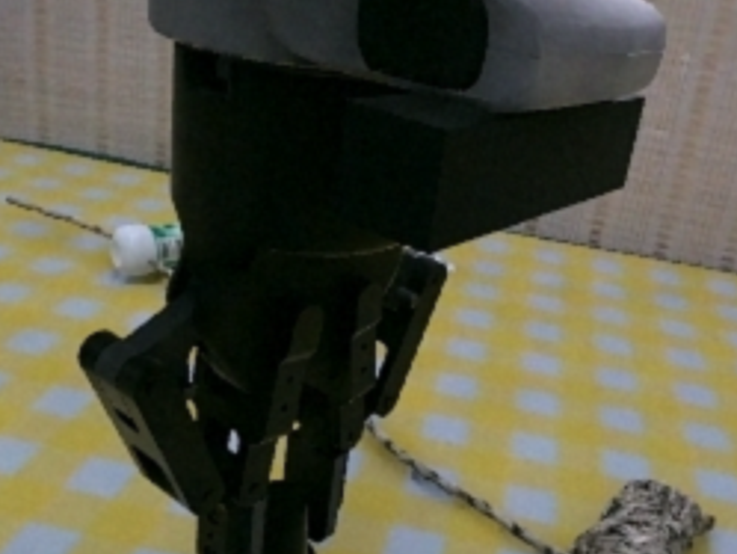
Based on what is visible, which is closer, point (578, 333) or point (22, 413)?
point (22, 413)

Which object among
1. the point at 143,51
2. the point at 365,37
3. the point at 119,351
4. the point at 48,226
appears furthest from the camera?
the point at 143,51

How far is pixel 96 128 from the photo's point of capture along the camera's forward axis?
0.998 m

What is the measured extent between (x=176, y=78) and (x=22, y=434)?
0.313 meters

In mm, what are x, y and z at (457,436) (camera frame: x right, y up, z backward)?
(54, -96, -508)

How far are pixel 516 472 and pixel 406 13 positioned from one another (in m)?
0.359

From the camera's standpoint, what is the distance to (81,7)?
0.952 meters

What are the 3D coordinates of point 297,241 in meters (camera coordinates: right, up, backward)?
(-0.018, 0.009, -0.215)

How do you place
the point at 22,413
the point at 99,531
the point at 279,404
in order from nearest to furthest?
the point at 279,404 → the point at 99,531 → the point at 22,413

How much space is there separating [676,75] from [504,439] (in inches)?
19.01

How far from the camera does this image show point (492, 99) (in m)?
0.163

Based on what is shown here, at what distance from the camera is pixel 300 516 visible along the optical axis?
0.938 feet

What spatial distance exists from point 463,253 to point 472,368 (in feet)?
0.730

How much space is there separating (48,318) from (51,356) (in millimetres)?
54

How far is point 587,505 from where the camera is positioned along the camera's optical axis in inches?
18.10

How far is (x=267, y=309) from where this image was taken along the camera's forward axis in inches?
9.36

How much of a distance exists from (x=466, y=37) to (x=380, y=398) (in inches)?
6.39

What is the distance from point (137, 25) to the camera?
0.952 meters

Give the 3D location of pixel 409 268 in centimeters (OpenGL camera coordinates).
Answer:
(1.5, 0.3, -29.8)

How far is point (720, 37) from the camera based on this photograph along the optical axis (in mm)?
798

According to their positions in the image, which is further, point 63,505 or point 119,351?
point 63,505

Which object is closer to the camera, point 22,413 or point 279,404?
point 279,404

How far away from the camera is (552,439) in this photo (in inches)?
20.31
